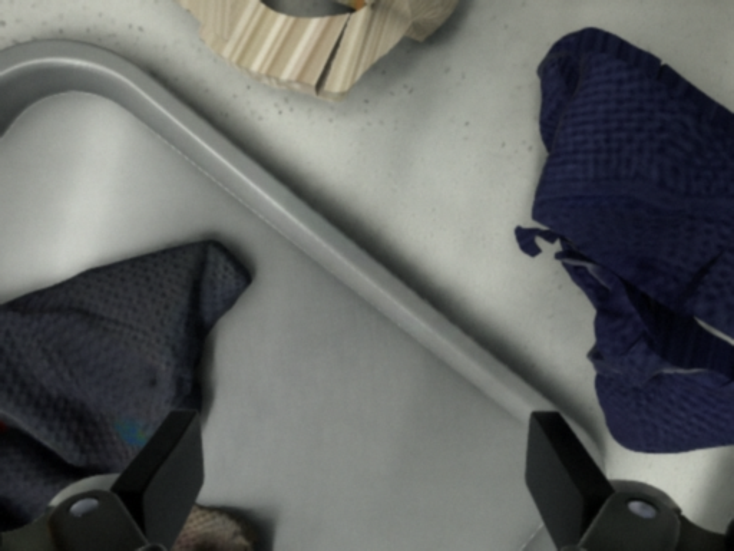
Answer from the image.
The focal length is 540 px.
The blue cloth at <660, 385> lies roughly 19.0 centimetres from the fingertips.
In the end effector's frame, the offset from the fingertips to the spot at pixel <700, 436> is 17.1 centimetres to the right, 6.8 centimetres down and 11.0 centimetres forward.
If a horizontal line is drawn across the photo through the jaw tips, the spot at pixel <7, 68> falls above it.
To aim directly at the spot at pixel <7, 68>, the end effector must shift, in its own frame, up.
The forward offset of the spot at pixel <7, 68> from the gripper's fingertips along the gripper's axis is 11.3 centimetres.
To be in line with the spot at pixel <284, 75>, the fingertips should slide 3.5 centimetres to the left.
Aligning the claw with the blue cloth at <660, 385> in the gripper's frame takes 14.8 centimetres to the right and 4.0 centimetres down.
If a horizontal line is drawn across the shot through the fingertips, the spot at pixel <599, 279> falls above it.
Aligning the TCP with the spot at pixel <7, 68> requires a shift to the left.
